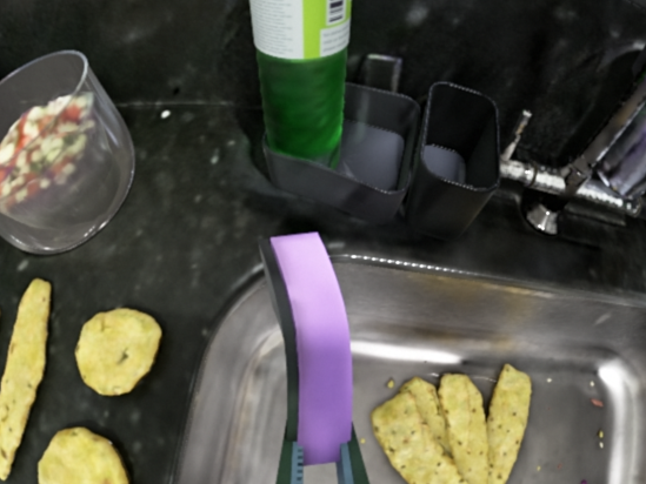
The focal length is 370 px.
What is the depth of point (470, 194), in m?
0.214
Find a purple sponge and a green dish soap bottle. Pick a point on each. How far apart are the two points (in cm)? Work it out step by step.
Purple sponge: pixel (304, 311), depth ≈ 15.3 cm
Green dish soap bottle: pixel (297, 38), depth ≈ 17.4 cm
Gap in the image plane ≈ 14.3 cm
Depth gap = 17.4 - 15.3 = 2.1 cm
Distance = √(gap in the image plane² + depth gap²) = √(14.3² + 2.1²) = 14.5 cm
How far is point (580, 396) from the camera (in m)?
0.366
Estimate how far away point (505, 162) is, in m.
0.239
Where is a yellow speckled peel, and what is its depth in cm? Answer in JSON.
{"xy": [404, 431], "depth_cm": 35.5}
